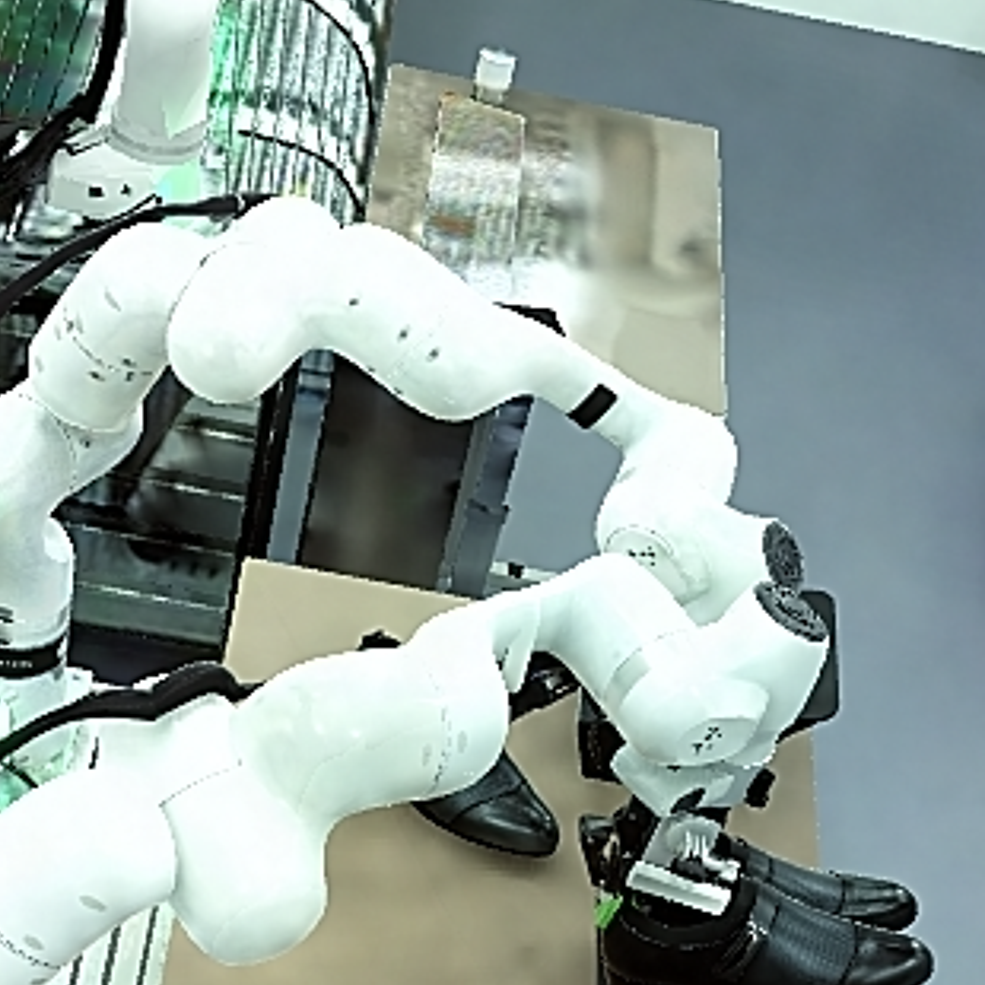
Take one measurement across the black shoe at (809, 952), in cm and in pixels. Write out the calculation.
Real size ≈ 28.1 cm
Edge pixels: (600, 928), (933, 967)
Size in pixels = sqrt((933 - 600)^2 + (967 - 928)^2) = 335 px
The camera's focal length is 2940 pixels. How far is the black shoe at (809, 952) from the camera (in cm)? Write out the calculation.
Depth = focal length * real size / size in pixels = 2940 * 28.1 / 335 = 246.6 cm
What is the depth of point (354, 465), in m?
4.170
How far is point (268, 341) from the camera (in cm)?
244.3
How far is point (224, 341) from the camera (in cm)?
243.2
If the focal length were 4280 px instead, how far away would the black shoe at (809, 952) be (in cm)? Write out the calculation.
Depth = focal length * real size / size in pixels = 4280 * 28.1 / 335 = 359.0 cm
